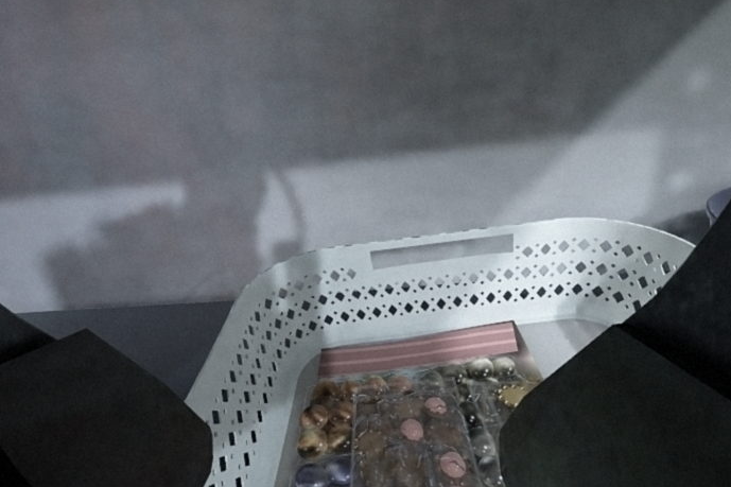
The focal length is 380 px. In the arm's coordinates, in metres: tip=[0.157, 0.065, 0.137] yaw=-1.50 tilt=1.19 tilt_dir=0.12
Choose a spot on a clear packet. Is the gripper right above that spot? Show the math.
Clear packet: at (390, 467)
Where the gripper would land: below the picture
Offset right in the picture ≈ 0.001 m
Offset up in the picture ≈ 0.043 m
Picture right, in the arm's axes = (cos(yaw), sin(yaw)) = (cos(-1.50), sin(-1.50)) = (0.071, -0.997)
Picture up, in the arm's axes = (-sin(yaw), cos(yaw)) = (0.997, 0.071)
Move = offset right × picture right + offset up × picture up = 0.001 × (0.071, -0.997) + 0.043 × (0.997, 0.071) = (0.043, 0.002) m
Goal = tip + move = (0.157, 0.065) + (0.043, 0.002) = (0.200, 0.067) m
Length of the move = √(0.043² + 0.002²) = 0.043 m
Lined up (within 0.02 m)? 0.043 ≥ 0.02, so no
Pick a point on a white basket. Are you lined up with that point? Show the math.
White basket: at (274, 450)
Where the gripper would land: below the picture
Offset right in the picture ≈ -0.063 m
Offset up in the picture ≈ 0.073 m
Picture right, in the arm's axes = (cos(yaw), sin(yaw)) = (cos(-1.50), sin(-1.50)) = (0.071, -0.997)
Picture up, in the arm's axes = (-sin(yaw), cos(yaw)) = (0.997, 0.071)
Move = offset right × picture right + offset up × picture up = -0.063 × (0.071, -0.997) + 0.073 × (0.997, 0.071) = (0.068, 0.068) m
Goal = tip + move = (0.157, 0.065) + (0.068, 0.068) = (0.225, 0.133) m
Length of the move = √(0.068² + 0.068²) = 0.096 m
Lined up (within 0.02 m)? 0.096 ≥ 0.02, so no
